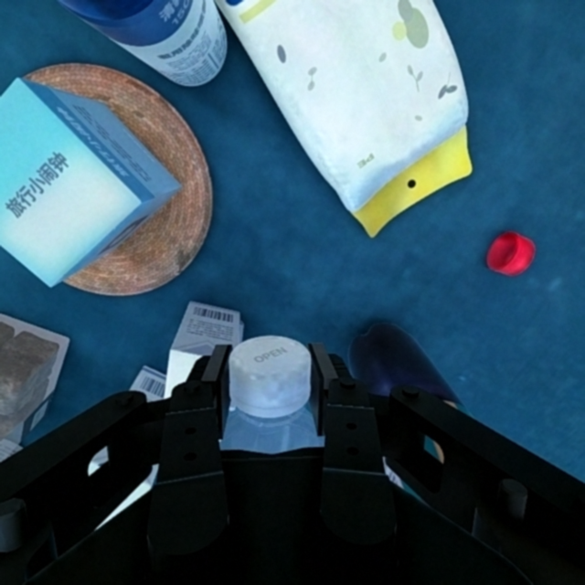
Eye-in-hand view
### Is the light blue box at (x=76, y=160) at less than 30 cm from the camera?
Yes.

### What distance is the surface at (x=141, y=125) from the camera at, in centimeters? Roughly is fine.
About 24 cm.

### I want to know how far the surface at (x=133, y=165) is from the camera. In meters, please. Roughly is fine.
About 0.20 m.

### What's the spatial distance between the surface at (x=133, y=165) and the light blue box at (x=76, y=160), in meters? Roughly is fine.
About 0.04 m.

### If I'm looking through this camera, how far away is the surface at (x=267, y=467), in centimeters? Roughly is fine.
About 8 cm.

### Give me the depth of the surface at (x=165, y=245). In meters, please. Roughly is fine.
About 0.27 m.

